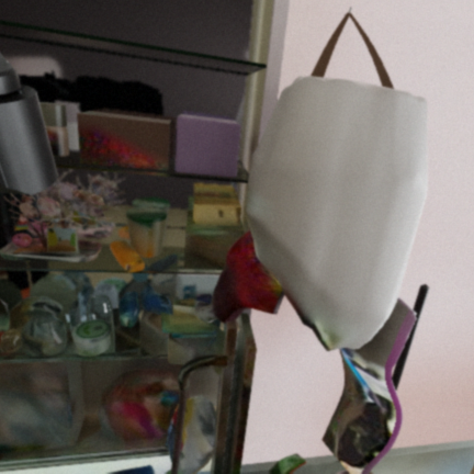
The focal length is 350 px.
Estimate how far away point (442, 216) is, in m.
1.028
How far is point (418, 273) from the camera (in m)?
1.089
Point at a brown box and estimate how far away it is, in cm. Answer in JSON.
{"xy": [96, 136], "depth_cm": 79.1}
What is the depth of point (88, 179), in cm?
94.7
